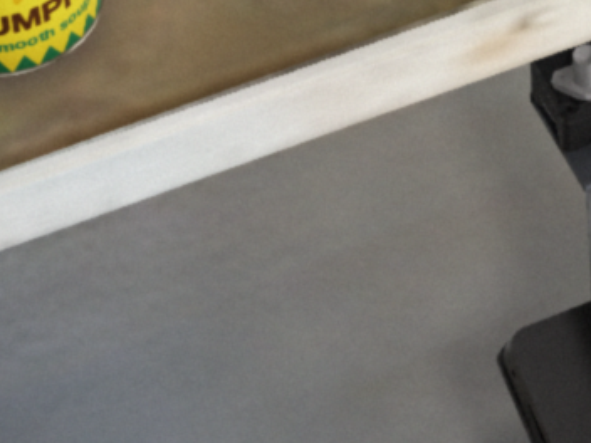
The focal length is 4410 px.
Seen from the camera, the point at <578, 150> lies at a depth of 1.28 m.
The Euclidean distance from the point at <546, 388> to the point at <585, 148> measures 0.07 m.
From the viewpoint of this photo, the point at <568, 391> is 1.26 m away.
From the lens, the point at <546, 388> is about 1.26 m away.
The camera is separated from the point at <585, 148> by 1.28 m.
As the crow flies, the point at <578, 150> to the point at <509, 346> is 0.06 m.
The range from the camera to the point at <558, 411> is 1.25 m.
